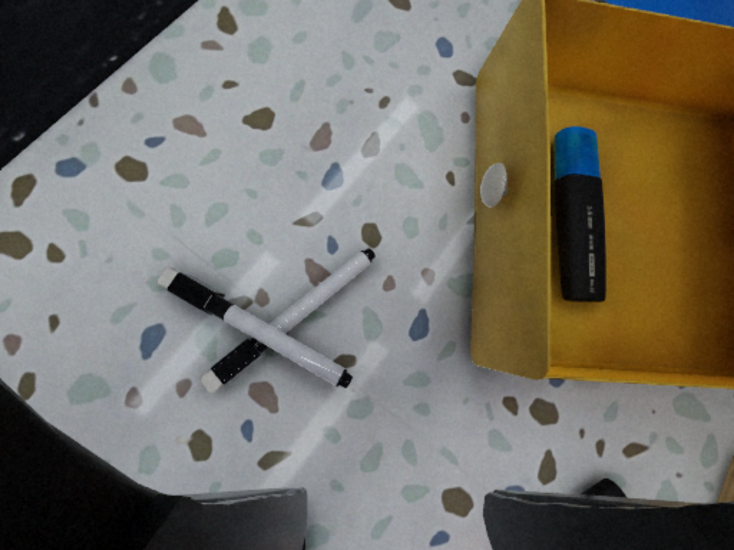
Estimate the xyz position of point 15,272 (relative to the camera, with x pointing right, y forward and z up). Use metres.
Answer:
(-0.184, 0.179, 0.001)

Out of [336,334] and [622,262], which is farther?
[622,262]

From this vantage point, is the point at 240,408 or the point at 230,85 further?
the point at 230,85

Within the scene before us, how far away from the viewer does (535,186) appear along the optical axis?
147 mm

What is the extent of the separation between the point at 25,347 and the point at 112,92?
0.148m

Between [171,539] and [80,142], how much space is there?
0.780 ft

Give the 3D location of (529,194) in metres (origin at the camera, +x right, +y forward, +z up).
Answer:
(0.072, 0.151, 0.036)

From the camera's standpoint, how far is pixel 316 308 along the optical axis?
0.636 feet

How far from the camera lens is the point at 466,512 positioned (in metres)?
0.187

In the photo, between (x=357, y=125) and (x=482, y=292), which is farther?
(x=357, y=125)

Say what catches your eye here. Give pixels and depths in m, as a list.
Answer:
- black capped white marker (251,325): 0.169 m
- blue capped black highlighter (584,195): 0.198 m

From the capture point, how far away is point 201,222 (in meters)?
0.194

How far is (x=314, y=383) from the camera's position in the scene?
0.188 meters

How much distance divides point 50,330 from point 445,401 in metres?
0.213

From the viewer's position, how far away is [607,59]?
7.92 inches

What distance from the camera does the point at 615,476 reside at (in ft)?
0.653

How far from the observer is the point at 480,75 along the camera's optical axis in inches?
8.46

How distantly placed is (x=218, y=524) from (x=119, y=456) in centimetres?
18.0
